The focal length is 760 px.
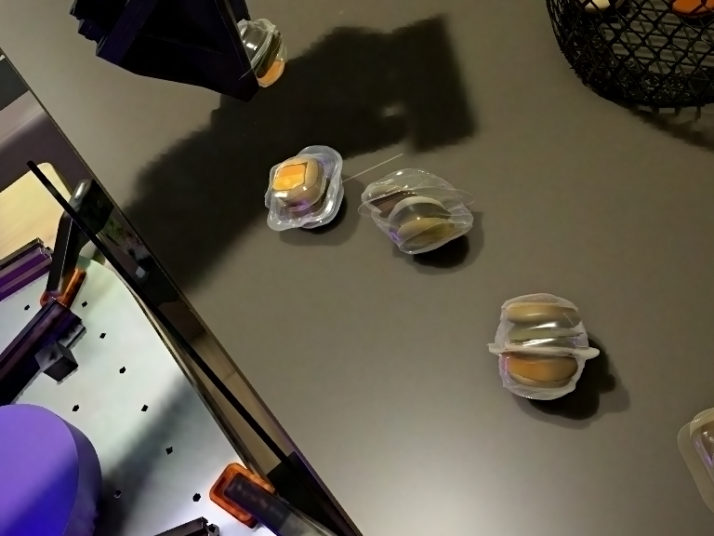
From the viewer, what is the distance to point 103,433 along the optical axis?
48.8 cm

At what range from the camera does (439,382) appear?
0.999 ft

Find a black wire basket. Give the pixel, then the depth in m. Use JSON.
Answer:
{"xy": [703, 90], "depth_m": 0.329}

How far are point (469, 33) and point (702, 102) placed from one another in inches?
5.33

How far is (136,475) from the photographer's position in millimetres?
461

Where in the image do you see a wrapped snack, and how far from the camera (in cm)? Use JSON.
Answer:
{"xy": [265, 41], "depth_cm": 39.9}

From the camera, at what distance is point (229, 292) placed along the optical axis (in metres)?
0.372

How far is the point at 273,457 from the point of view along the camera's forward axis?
1375mm

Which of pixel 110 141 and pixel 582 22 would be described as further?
pixel 110 141

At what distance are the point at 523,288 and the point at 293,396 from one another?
108 mm

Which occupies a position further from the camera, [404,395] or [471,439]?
[404,395]

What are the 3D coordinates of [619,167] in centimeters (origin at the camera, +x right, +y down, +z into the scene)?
(11.6, -4.4, 33.4)

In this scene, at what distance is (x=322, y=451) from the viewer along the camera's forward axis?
0.305 m

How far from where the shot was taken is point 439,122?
15.33 inches

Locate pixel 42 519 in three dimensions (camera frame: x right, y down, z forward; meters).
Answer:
(-0.181, 0.145, 0.437)

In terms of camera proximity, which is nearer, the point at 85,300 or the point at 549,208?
the point at 549,208

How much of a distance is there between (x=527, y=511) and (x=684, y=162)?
0.538 feet

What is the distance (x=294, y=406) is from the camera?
322 millimetres

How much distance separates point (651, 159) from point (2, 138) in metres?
1.070
